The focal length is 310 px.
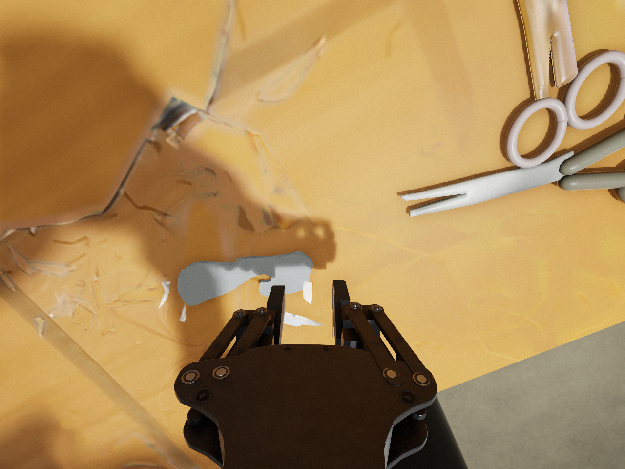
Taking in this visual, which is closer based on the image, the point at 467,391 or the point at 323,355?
the point at 323,355

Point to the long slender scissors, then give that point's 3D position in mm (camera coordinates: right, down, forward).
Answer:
[557,35], at (120, -97, 153)

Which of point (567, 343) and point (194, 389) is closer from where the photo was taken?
point (194, 389)

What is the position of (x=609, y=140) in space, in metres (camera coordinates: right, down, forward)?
(0.160, -0.050, 0.168)

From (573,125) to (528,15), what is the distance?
62 mm

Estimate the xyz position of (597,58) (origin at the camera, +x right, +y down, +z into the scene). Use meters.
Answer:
(0.141, -0.087, 0.155)

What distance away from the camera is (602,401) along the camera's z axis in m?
1.31

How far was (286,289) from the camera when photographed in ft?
0.68

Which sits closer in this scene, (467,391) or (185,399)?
(185,399)

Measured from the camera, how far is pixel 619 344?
120.1cm

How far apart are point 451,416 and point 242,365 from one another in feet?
5.11

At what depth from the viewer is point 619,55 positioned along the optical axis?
155mm

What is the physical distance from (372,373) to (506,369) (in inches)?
56.86

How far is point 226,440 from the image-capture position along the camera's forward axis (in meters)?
0.09

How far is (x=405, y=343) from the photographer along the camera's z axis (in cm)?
12.5

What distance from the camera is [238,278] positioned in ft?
0.67

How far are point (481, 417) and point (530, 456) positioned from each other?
1.211 feet

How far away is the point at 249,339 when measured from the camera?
131 mm
